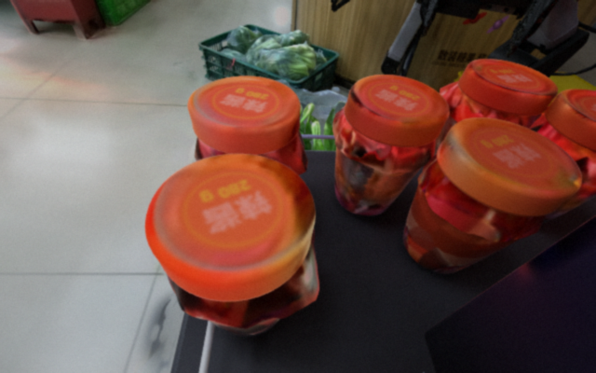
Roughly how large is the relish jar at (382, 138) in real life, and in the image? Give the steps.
True size ≈ 14.4 cm
Edges: (354, 213), (406, 77)
Apparent size = √((406 - 354)² + (213 - 77)²) = 146 px
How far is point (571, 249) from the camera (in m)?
0.120
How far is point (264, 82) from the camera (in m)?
0.240
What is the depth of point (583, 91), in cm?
26.8
